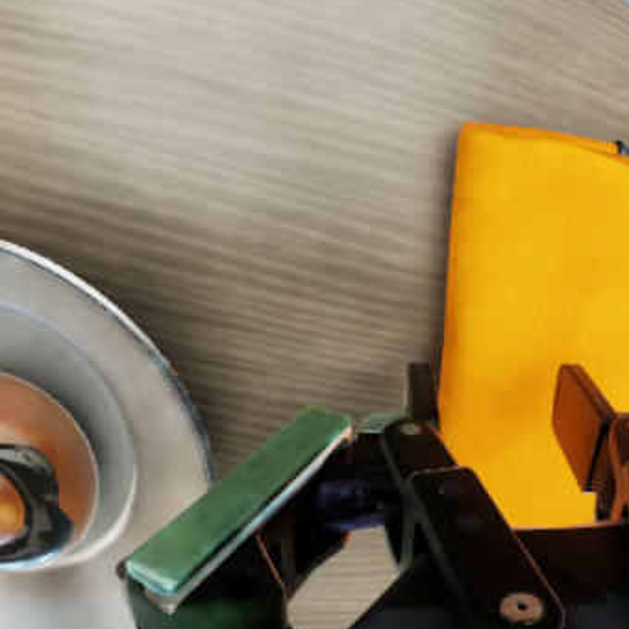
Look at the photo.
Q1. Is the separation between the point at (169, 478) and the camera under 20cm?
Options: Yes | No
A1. Yes

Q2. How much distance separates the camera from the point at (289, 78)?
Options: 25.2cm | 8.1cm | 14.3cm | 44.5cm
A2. 14.3cm

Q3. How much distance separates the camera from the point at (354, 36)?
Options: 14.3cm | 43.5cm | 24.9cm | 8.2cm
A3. 14.3cm

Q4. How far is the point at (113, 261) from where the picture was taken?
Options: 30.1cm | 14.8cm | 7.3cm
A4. 14.8cm

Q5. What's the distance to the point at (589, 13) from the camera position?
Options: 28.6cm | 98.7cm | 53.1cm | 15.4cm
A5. 15.4cm

